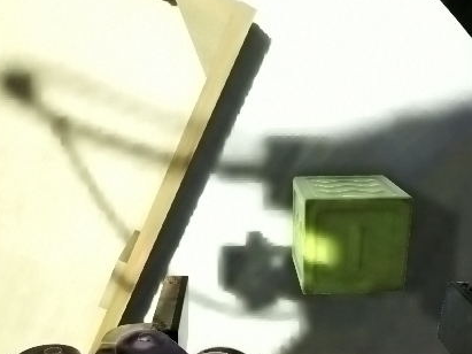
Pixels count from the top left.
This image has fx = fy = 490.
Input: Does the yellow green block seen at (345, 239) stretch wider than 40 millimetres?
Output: yes
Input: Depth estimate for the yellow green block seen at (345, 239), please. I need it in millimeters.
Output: 253
